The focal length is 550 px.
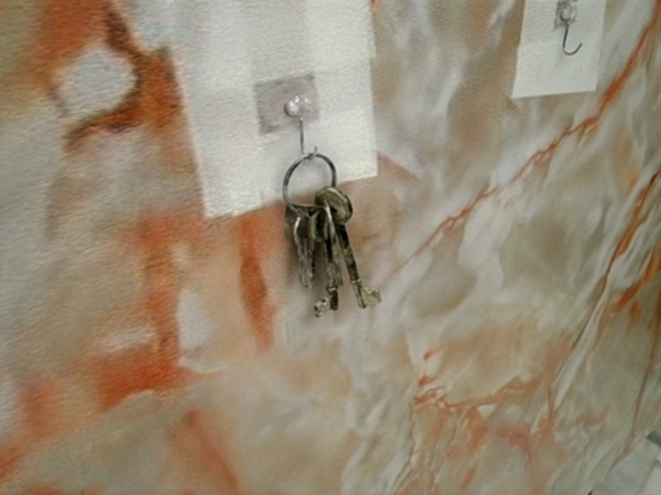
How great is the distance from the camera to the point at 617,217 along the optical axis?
524 millimetres

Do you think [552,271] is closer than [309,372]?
No

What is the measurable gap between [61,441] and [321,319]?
14.8cm

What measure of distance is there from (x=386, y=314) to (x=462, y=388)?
145 millimetres

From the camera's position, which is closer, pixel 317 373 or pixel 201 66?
pixel 201 66

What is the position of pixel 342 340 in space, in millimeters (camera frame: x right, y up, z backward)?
(8, -59, -347)

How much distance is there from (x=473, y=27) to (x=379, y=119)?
8.3 cm

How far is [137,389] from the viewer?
26.8 cm

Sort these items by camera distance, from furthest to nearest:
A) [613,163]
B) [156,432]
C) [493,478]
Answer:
[493,478], [613,163], [156,432]

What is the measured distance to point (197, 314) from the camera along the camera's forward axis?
0.27 meters

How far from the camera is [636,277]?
2.002 feet

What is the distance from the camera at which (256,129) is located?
25.6cm

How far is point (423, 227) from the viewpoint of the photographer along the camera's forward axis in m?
0.35

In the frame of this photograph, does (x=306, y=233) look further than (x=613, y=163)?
No

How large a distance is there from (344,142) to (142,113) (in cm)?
10.8

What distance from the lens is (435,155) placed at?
0.34 metres

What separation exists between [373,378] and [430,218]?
4.65 inches

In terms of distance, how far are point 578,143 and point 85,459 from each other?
402 millimetres

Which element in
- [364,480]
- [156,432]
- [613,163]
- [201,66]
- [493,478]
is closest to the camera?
[201,66]

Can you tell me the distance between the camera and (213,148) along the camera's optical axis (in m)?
0.25

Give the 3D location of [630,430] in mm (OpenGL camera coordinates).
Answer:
(452, -276, -824)

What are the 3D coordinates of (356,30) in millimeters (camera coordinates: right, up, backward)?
(13, 108, -270)

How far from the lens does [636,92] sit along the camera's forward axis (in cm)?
45.9
